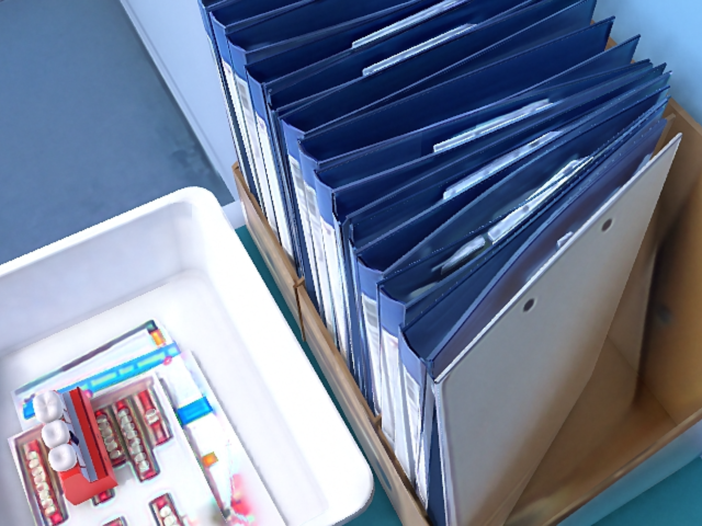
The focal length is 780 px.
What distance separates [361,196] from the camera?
0.45 metres

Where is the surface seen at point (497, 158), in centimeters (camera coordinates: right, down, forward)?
(8.4, -6.0, 45.1)

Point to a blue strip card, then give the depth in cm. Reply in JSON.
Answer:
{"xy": [151, 344], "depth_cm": 72.6}

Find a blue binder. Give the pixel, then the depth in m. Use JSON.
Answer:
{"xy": [417, 202], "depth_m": 0.444}

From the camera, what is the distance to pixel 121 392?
2.282 ft

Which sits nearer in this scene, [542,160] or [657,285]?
[542,160]

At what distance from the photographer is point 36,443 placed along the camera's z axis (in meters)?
0.67

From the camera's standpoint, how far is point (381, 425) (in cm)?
59.4

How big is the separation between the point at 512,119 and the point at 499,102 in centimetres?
1.4

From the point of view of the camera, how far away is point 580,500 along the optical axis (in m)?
0.49

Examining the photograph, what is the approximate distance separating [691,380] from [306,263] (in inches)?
12.56

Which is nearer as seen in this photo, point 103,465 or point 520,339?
point 520,339

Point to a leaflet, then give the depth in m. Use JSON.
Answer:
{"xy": [206, 437], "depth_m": 0.675}

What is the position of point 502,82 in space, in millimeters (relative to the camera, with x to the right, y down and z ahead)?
(98, -117, 509)

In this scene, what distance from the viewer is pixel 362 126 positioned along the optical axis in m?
0.48

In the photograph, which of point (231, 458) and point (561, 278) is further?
point (231, 458)

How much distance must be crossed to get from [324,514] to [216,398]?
19.5cm

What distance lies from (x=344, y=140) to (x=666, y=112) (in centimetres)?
21.8

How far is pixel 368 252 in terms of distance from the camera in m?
0.42

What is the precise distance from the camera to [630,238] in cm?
50.0
